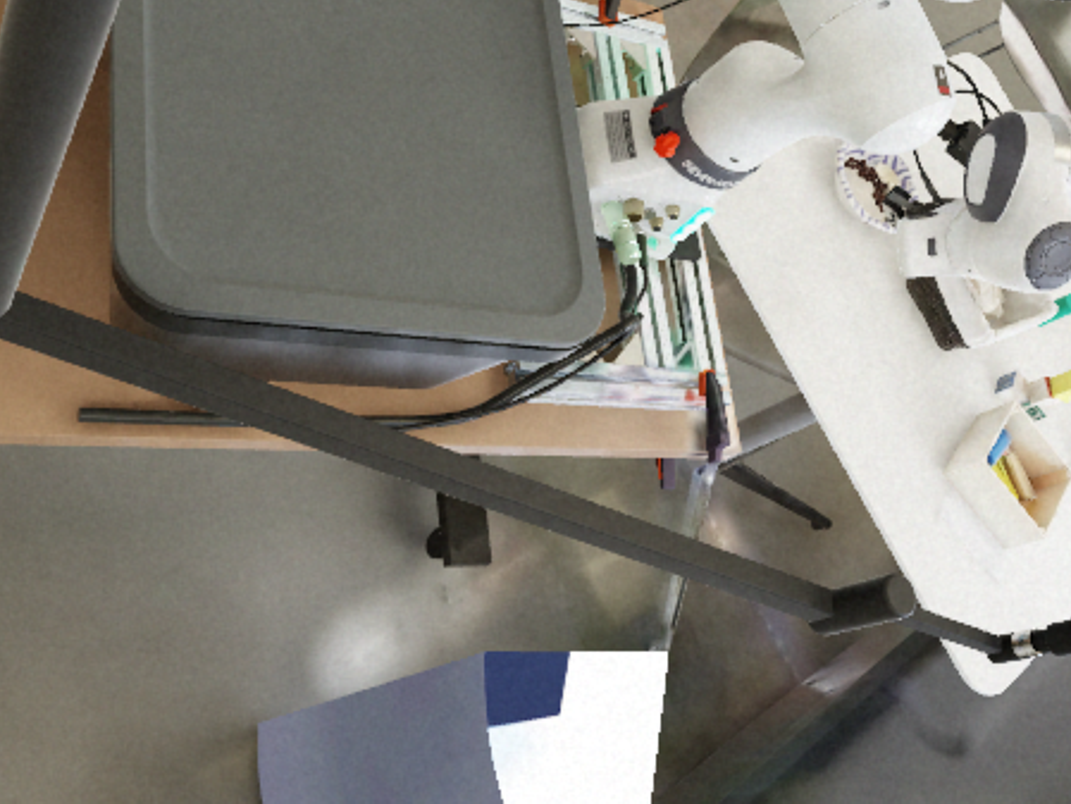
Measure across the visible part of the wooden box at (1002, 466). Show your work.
Actual span ≈ 15.9 cm
Endpoints: (970, 426), (1051, 526)
Apparent span = √((1051 - 970)² + (526 - 426)²) = 129 px
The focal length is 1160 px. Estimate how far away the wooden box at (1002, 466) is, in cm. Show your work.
Distance from the camera = focal length · actual span / apparent span = 1160 · 15.9 / 129 = 143.0 cm
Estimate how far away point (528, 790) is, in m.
1.12
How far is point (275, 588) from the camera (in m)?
1.72
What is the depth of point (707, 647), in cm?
210.5
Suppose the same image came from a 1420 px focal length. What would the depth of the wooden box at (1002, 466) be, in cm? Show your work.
Distance from the camera = focal length · actual span / apparent span = 1420 · 15.9 / 129 = 175.0 cm
